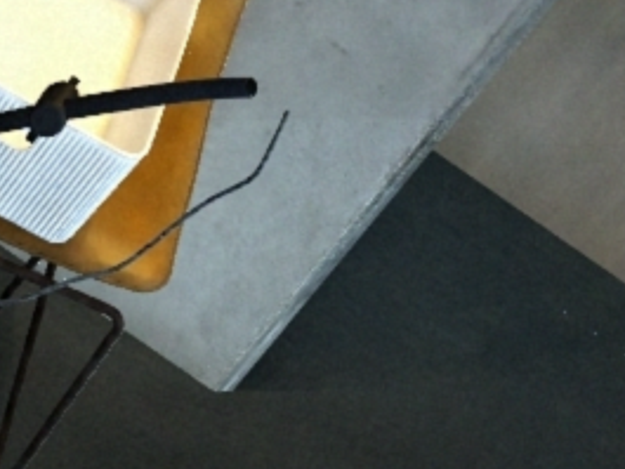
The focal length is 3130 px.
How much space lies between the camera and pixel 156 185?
121.65 inches

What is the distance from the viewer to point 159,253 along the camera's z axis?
9.944 ft

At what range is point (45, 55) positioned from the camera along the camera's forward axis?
3.135 m

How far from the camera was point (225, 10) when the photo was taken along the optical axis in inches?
128.71

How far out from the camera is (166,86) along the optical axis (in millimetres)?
2442

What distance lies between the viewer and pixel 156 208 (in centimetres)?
306.7
